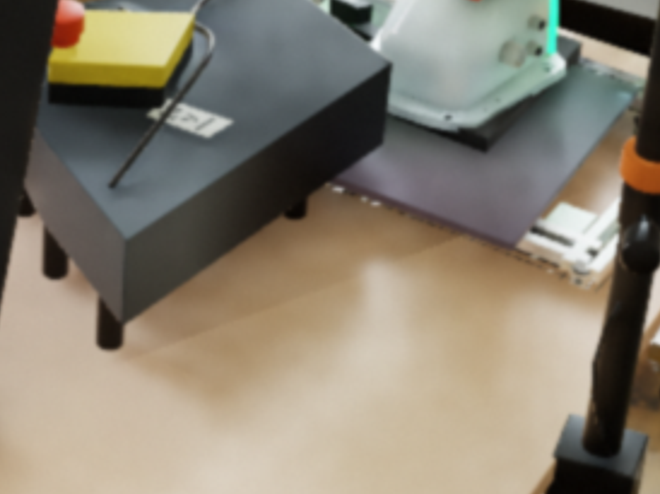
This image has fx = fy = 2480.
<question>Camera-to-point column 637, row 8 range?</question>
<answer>3.13 m</answer>
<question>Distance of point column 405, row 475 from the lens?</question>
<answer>2.01 m</answer>
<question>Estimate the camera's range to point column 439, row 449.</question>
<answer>2.04 m</answer>
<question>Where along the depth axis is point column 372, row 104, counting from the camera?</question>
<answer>2.23 m</answer>
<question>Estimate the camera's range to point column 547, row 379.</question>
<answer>2.12 m</answer>
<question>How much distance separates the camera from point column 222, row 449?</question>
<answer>2.02 m</answer>
